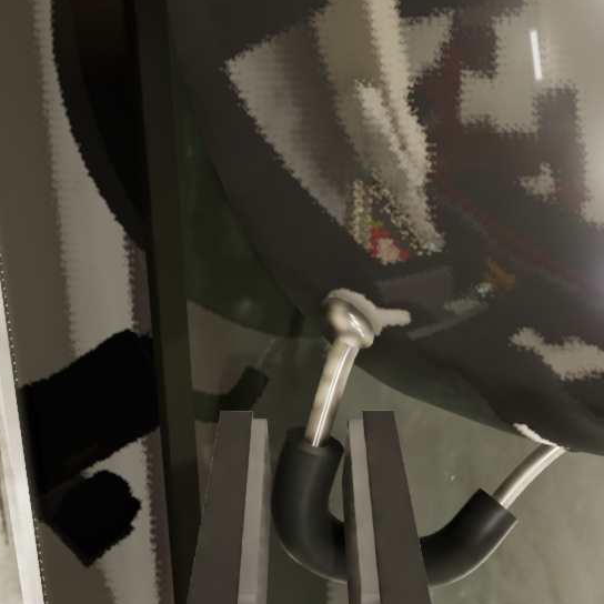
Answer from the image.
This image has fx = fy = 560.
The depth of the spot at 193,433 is eighteen centimetres.
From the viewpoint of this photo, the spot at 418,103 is seven centimetres away.
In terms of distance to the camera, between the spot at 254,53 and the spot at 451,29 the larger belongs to the spot at 254,53.
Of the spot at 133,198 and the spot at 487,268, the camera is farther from the spot at 133,198.
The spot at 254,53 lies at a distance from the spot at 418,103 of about three centimetres.
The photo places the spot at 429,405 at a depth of twenty-four centimetres.
